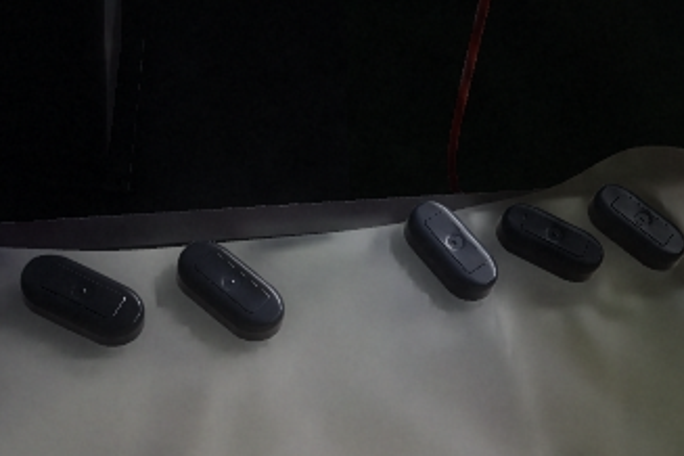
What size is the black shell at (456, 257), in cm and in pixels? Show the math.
Real size ≈ 5.7 cm
Opposite edges: (413, 209), (489, 294)
Size in the image = √((489 - 413)² + (294 - 209)²) = 114 px
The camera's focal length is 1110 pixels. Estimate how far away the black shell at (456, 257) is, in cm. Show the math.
Depth = focal length · real size / size in the image = 1110 · 5.7 / 114 = 55.5 cm
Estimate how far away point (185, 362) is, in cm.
49.5
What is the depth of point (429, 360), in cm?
52.6
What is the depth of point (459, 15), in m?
1.389
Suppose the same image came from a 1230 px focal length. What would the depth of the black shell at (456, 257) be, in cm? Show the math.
Depth = focal length · real size / size in the image = 1230 · 5.7 / 114 = 61.5 cm
